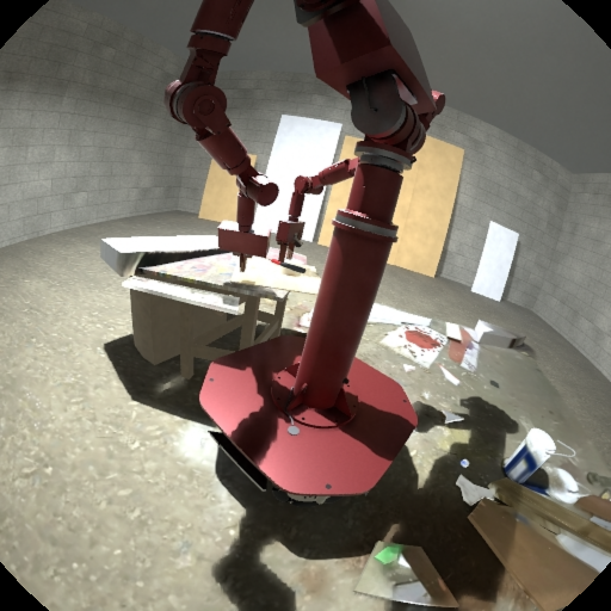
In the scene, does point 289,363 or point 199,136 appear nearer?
point 199,136

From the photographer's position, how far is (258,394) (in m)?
0.697

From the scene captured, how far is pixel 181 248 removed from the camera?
899 mm

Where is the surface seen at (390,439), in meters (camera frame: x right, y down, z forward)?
(0.221, 0.348, 0.631)

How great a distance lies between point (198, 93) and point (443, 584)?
114.7cm

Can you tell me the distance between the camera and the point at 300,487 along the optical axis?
1.537 ft

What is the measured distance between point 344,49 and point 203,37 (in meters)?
0.261

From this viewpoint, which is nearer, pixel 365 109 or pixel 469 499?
pixel 365 109

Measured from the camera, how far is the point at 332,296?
22.40 inches

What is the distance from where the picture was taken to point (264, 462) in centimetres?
50.8

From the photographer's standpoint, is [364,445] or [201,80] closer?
[201,80]

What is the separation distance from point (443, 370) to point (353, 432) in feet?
3.548

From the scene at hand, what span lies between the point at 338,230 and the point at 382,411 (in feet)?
1.699

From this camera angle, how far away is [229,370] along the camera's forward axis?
2.481ft

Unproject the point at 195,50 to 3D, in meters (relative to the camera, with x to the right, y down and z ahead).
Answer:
(-0.156, -0.359, 0.246)

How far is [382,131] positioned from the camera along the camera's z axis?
413 mm

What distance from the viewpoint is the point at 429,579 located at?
412 millimetres
